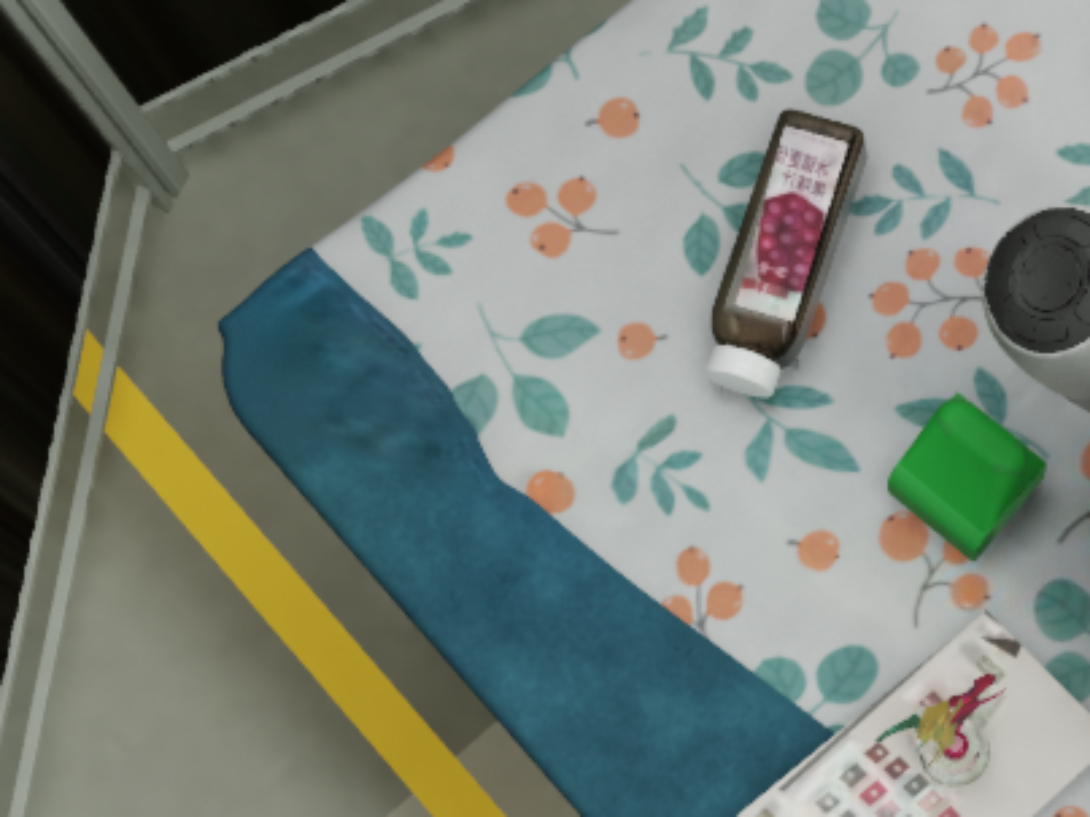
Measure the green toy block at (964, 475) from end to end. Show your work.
True span: about 6.9 cm
Opposite edges: (917, 438), (1013, 514)
Span in the image = sqrt((1013 - 917)^2 + (514 - 438)^2) = 122 px
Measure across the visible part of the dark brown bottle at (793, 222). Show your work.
True span: about 14.5 cm
Opposite edges: (750, 350), (829, 118)
Span in the image = sqrt((829 - 750)^2 + (350 - 118)^2) = 245 px
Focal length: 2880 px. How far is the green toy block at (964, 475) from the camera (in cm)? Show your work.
Distance from the camera = focal length * true span / span in the image = 2880 * 6.9 / 122 = 162.9 cm
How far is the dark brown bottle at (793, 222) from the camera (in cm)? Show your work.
Distance from the camera = focal length * true span / span in the image = 2880 * 14.5 / 245 = 170.4 cm
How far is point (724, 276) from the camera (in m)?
1.65
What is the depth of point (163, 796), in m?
2.38
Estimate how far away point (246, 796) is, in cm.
238.4
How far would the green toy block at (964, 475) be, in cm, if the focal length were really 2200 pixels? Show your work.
Distance from the camera = focal length * true span / span in the image = 2200 * 6.9 / 122 = 124.4 cm
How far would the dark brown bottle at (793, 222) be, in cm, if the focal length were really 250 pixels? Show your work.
Distance from the camera = focal length * true span / span in the image = 250 * 14.5 / 245 = 14.8 cm
